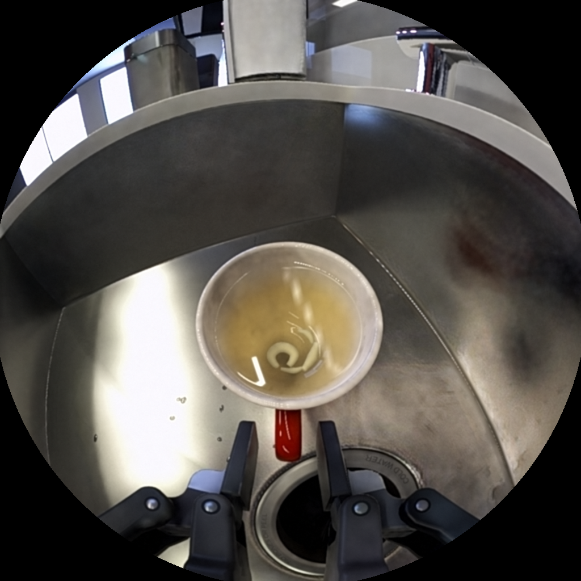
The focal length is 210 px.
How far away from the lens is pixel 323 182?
0.209 meters

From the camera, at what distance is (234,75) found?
0.207 metres

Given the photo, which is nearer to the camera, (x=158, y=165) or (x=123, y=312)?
(x=158, y=165)

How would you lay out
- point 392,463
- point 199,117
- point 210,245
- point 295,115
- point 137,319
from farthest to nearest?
point 210,245, point 137,319, point 295,115, point 199,117, point 392,463

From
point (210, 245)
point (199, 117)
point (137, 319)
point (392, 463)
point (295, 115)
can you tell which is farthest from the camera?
point (210, 245)

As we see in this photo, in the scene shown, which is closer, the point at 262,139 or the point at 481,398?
the point at 481,398

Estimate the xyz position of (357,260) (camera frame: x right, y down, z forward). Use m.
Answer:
(0.069, -0.031, 0.202)

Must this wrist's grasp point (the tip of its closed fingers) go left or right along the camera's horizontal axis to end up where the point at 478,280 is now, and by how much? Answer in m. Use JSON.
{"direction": "right", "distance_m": 0.125}

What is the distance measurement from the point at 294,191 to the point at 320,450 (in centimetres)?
22.4

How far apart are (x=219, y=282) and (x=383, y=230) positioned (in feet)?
0.503

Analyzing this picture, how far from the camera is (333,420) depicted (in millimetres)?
119

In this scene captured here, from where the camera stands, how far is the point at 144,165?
12.3 cm

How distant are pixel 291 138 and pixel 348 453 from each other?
263mm

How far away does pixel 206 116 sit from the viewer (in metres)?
0.116

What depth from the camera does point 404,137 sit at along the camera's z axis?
0.107 m

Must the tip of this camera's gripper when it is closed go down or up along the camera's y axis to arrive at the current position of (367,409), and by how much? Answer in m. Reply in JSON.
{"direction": "down", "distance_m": 0.018}

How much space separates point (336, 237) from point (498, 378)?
0.700 ft

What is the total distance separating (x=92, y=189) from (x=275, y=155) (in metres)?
0.182

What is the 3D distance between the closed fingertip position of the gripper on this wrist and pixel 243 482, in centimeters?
3.6

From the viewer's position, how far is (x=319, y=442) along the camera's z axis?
0.069m

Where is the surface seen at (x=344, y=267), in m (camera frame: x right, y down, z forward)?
(0.031, -0.013, 0.114)

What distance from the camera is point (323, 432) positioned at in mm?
68

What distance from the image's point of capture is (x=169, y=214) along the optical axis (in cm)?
17.0

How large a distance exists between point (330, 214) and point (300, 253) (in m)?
0.152

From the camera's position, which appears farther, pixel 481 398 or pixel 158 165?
pixel 158 165

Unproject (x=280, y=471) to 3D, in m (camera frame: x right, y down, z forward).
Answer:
(-0.007, 0.118, 0.097)

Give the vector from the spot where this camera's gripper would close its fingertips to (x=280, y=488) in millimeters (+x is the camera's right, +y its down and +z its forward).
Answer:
(-6, 63, 11)
